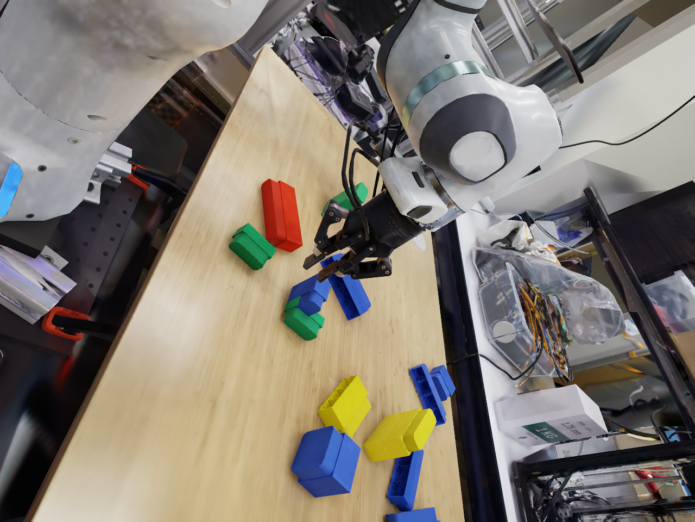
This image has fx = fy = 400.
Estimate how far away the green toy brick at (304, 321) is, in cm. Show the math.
True size ≈ 6.9 cm
Edges: (286, 304), (317, 332)
Size in pixels = sqrt((317 - 286)^2 + (332 - 304)^2) = 42 px
Distance = focal length * true size / size in pixels = 400 * 6.9 / 42 = 65.7 cm
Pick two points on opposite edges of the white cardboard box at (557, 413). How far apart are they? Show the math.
True size ≈ 27.5 cm
Edges: (497, 424), (598, 407)
Size in pixels = sqrt((598 - 497)^2 + (424 - 407)^2) = 102 px
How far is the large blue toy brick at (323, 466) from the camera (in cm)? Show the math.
True size ≈ 9.8 cm
Edges: (316, 497), (333, 426)
Size in pixels = sqrt((333 - 316)^2 + (497 - 426)^2) = 73 px
Distance = focal length * true size / size in pixels = 400 * 9.8 / 73 = 53.7 cm
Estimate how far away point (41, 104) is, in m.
0.318
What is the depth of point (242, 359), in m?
0.553
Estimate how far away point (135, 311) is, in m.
0.464
